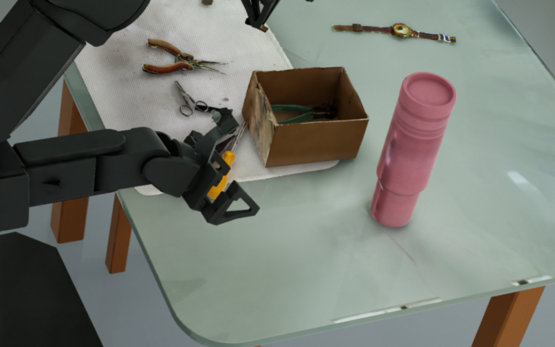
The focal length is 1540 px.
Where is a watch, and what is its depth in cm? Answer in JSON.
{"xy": [400, 27], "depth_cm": 278.7}
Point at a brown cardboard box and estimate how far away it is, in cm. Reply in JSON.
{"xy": [288, 89], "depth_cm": 254.4}
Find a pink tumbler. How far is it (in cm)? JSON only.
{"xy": [405, 156], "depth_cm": 230.4}
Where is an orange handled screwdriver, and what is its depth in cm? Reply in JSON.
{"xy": [226, 155], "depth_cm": 244.1}
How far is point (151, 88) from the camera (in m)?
2.56
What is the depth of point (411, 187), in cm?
234.5
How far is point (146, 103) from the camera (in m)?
2.53
